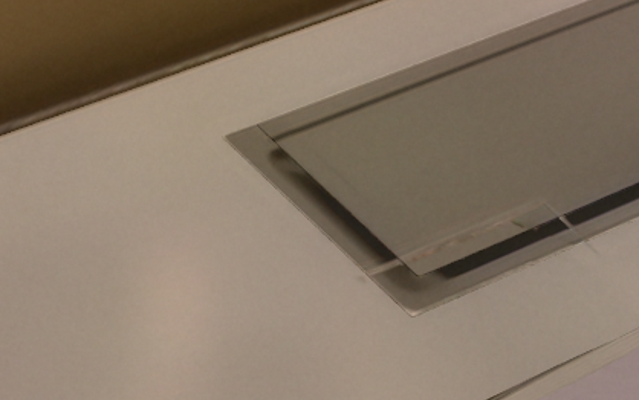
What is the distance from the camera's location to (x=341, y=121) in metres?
1.867

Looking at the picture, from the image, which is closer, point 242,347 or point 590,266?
point 242,347

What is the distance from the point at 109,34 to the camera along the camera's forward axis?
184.8cm

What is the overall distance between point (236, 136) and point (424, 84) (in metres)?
0.124

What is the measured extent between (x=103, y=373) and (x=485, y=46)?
0.363 m

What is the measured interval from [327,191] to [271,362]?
13.2 cm

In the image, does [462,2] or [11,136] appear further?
[462,2]

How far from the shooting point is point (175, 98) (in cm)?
184.5

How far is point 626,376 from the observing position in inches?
64.25

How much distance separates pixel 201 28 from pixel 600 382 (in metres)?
0.374

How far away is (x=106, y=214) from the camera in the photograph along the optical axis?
5.785ft

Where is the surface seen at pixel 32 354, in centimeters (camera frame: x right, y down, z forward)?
(-12.8, 6.9, 167.5)

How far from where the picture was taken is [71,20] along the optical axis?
181.5cm

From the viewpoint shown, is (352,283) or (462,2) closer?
(352,283)

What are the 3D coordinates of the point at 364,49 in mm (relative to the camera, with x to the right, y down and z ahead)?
(23, -77, 1922)

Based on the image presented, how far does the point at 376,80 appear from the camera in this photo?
190.1 centimetres

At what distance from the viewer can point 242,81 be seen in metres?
1.871
